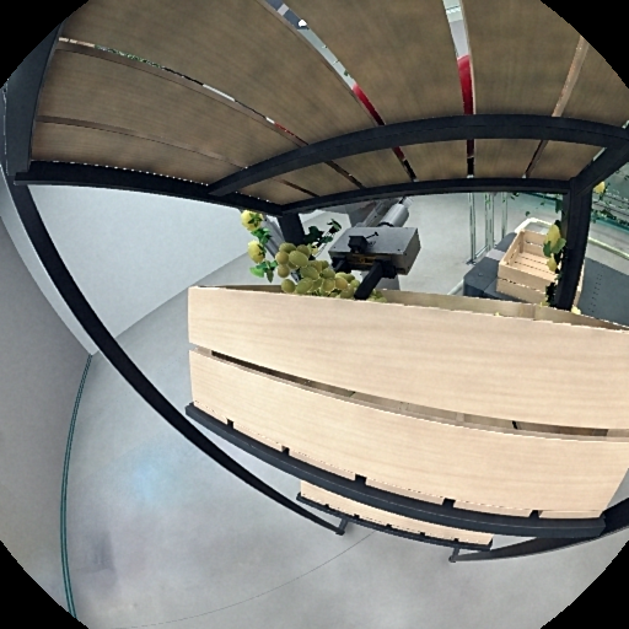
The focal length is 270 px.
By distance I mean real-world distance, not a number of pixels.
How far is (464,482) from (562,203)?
1.130ft

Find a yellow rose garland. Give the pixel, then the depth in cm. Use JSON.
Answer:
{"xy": [550, 242], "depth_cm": 25.4}

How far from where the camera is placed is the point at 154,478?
4.146ft

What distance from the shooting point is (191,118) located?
14.3 cm

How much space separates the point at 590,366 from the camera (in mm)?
95

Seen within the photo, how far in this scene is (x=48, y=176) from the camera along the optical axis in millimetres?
124

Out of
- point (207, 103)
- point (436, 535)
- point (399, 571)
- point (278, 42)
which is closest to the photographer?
point (278, 42)

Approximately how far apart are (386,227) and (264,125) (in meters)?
0.337

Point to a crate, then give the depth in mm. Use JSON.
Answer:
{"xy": [251, 37], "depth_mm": 78}

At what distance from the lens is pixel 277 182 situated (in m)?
0.305

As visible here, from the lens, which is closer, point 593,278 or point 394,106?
point 394,106

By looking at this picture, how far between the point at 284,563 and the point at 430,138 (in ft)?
4.503

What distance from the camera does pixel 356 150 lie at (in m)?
0.199

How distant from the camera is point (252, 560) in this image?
0.810 metres

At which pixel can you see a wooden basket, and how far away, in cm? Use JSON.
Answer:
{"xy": [428, 335], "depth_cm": 15.0}

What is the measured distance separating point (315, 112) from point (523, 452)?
275 millimetres

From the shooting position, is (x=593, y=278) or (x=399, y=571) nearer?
(x=399, y=571)

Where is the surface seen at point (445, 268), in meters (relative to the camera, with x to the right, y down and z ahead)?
(1.093, -0.385, 2.022)

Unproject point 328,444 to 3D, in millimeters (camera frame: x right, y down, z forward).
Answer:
(11, 102, 193)

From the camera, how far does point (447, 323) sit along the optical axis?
0.144 m
